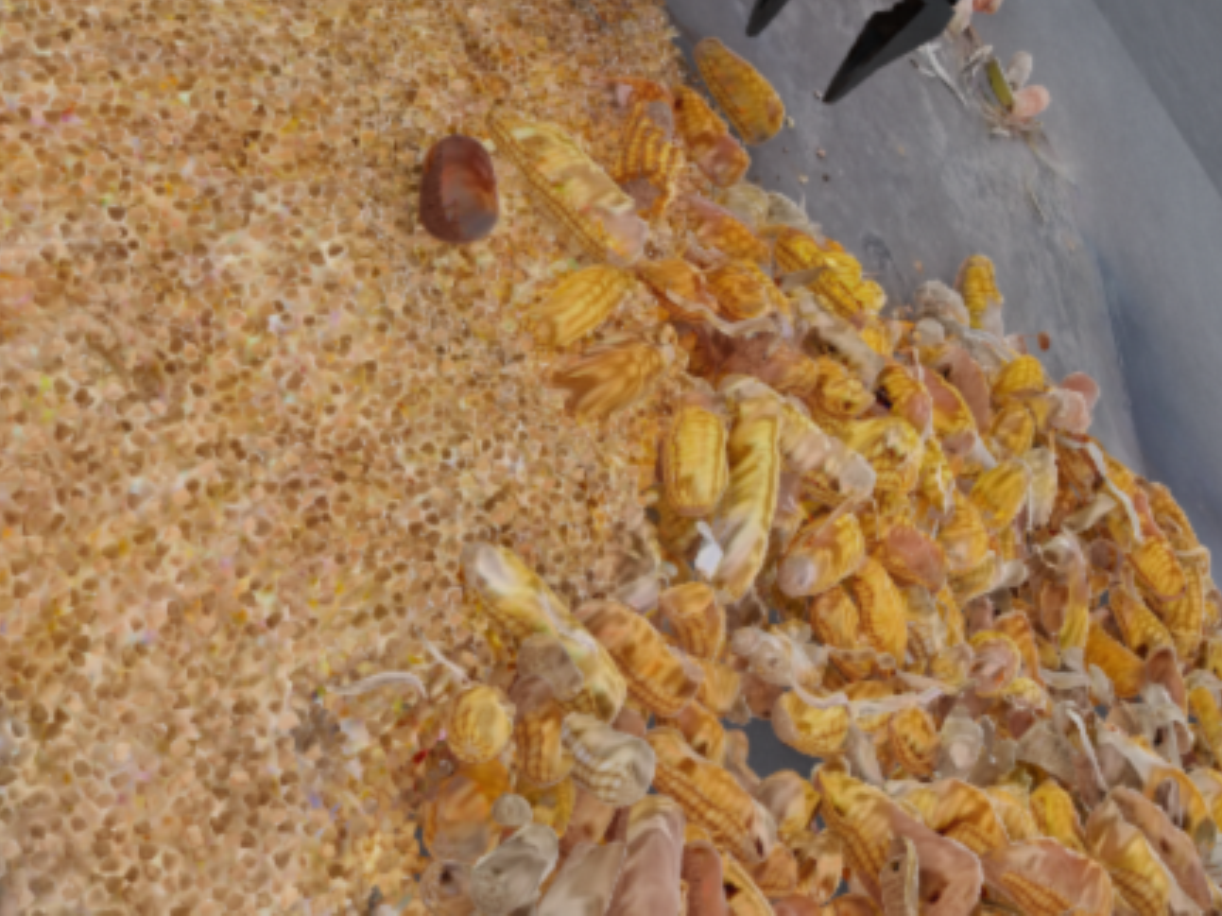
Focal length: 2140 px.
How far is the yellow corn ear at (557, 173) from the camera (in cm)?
113.4
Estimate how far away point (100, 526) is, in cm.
79.9
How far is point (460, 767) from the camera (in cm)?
89.7
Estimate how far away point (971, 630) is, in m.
1.332
